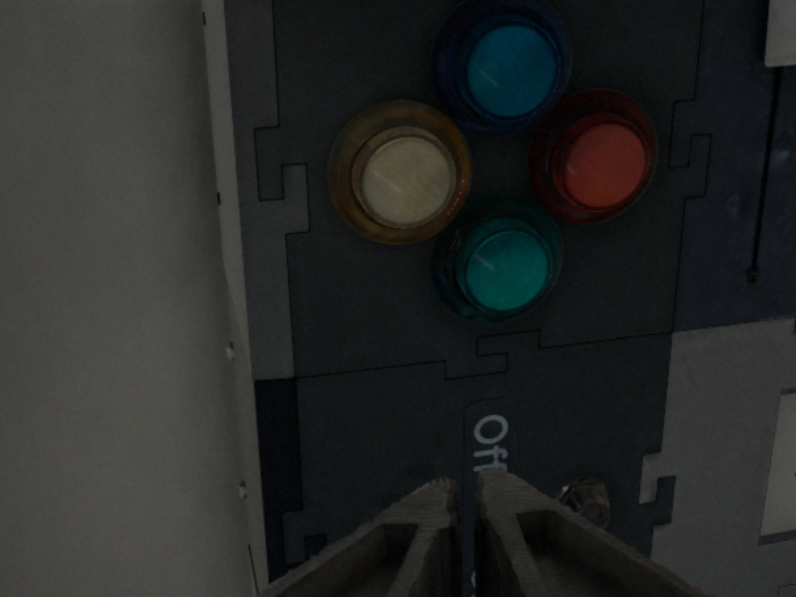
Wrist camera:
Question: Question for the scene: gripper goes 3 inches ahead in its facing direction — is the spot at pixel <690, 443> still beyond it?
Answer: yes

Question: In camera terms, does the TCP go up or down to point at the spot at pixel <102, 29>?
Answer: up

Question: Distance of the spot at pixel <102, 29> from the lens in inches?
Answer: approximately 12.0 inches

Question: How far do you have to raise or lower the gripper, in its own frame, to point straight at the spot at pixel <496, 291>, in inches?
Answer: 0.6 inches down

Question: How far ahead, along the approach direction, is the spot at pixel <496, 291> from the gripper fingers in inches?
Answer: approximately 4.8 inches

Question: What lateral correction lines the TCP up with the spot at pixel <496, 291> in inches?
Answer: 0.3 inches right

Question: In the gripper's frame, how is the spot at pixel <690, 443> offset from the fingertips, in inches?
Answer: 2.5 inches right, 2.9 inches down, 6.0 inches forward

